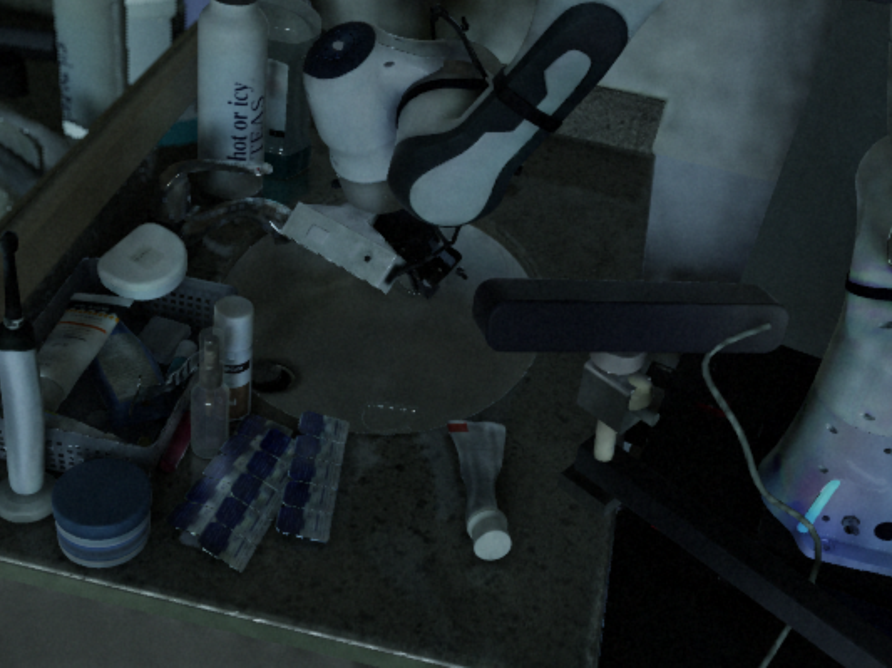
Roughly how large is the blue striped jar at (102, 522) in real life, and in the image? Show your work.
Real size ≈ 8.5 cm
Opposite edges: (102, 459), (102, 567)
Apparent size = 567 − 459 = 108 px
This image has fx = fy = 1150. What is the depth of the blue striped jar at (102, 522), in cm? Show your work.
Distance = focal length × real size / apparent size = 1150 × 8.5 / 108 = 90.5 cm
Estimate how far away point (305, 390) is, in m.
1.317
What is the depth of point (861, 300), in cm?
105.4
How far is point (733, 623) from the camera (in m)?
1.111
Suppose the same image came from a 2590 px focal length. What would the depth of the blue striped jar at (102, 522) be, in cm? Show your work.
Distance = focal length × real size / apparent size = 2590 × 8.5 / 108 = 203.8 cm
